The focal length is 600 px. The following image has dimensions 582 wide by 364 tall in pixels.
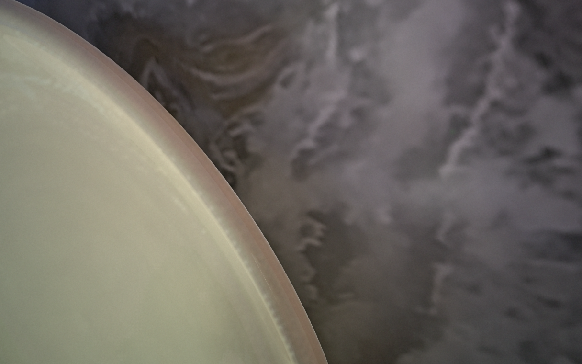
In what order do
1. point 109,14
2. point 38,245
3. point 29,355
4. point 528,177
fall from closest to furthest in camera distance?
1. point 528,177
2. point 109,14
3. point 38,245
4. point 29,355

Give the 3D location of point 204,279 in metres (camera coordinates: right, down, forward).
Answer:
(-0.015, 0.017, 0.105)

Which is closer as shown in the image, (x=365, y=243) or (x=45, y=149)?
(x=365, y=243)

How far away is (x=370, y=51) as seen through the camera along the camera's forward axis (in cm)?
7.8

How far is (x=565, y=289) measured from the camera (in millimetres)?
75

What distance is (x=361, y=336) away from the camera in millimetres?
97

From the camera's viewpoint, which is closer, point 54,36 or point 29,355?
point 54,36

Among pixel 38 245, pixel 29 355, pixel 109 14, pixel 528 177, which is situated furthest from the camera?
pixel 29 355

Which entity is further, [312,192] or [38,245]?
[38,245]

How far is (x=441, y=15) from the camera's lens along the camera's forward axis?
0.071 metres

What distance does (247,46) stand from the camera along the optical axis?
89mm

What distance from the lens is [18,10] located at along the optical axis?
84 mm

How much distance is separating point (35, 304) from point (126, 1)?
0.275 feet

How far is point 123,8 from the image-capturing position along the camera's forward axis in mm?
101

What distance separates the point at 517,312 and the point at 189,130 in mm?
59

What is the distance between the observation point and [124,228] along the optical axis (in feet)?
0.372

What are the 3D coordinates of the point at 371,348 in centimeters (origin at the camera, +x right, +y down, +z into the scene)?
(1.3, 2.7, 9.7)

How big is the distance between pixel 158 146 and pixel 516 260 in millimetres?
49

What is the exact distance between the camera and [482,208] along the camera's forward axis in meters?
0.077

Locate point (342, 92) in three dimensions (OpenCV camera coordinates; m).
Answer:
(0.007, -0.012, 0.083)

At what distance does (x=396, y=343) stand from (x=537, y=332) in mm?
22

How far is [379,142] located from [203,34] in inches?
1.30

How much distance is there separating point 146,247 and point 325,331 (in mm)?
37
